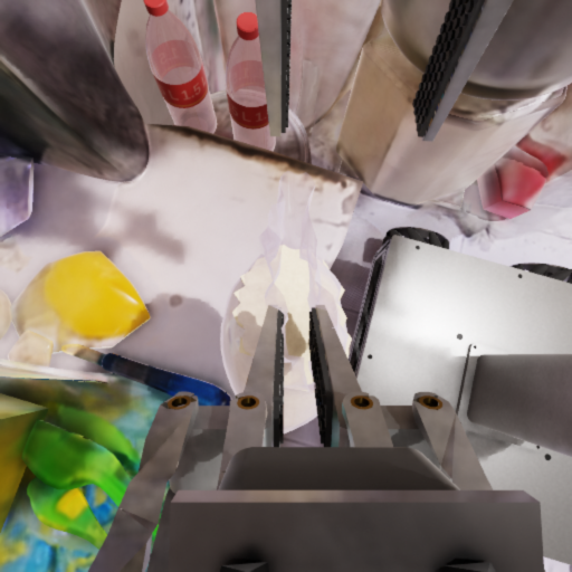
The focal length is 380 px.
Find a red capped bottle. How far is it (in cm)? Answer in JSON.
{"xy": [183, 104], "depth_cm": 69.5}
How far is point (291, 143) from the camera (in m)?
0.833
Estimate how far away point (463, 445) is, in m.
0.087
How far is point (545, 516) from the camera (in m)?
0.747
